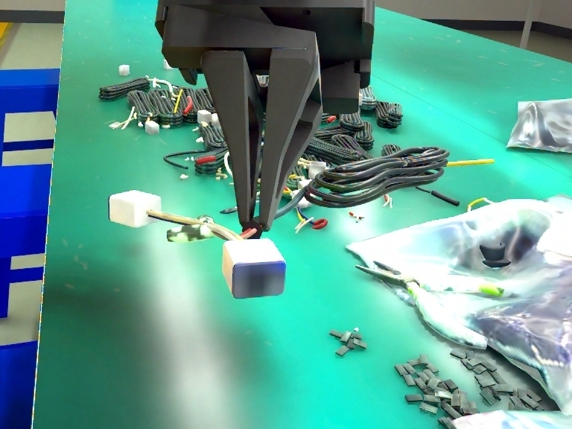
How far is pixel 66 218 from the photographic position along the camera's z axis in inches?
23.92

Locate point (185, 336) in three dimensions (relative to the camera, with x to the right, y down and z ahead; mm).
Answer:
(-75, 90, 445)

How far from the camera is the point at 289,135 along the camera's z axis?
0.270 meters

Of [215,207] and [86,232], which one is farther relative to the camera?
[215,207]

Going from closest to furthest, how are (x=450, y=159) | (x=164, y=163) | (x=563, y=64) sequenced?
1. (x=164, y=163)
2. (x=450, y=159)
3. (x=563, y=64)

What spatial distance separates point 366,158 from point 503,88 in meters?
0.666

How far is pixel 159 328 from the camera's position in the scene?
17.76 inches

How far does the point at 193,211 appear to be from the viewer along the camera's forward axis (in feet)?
2.104

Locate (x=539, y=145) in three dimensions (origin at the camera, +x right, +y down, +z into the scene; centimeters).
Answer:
(37.7, -10.3, 89.1)

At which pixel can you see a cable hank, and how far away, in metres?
[148, 114], 0.891 metres

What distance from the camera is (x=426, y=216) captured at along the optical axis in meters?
0.665

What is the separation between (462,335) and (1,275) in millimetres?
1507

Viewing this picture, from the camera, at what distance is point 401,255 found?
0.567 m

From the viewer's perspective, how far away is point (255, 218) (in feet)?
0.928

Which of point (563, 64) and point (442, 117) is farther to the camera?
point (563, 64)

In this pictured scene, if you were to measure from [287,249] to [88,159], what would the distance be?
32.9 centimetres

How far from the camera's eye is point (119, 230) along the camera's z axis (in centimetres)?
59.1

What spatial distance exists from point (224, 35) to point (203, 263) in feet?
0.994
